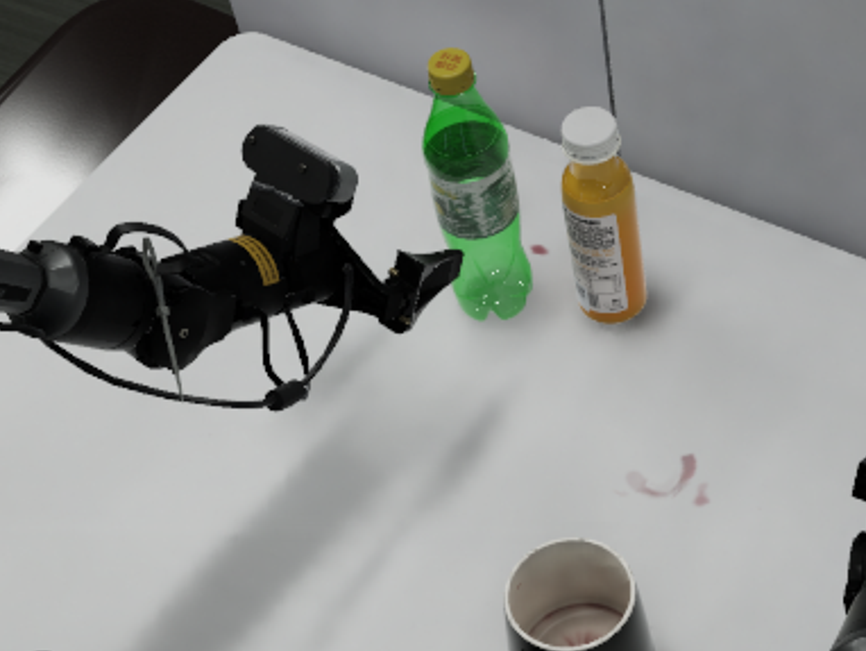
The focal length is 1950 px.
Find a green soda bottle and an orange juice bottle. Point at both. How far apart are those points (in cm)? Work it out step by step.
Green soda bottle: pixel (479, 162), depth ≈ 134.5 cm
Orange juice bottle: pixel (617, 257), depth ≈ 140.3 cm
Difference across the image ≈ 11.8 cm
Depth difference = 140.3 − 134.5 = 5.8 cm
Total distance = √(difference across the image² + depth difference²) = √(11.8² + 5.8²) = 13.1 cm
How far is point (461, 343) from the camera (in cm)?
146.8
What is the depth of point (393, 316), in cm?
127.3
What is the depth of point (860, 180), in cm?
142.2
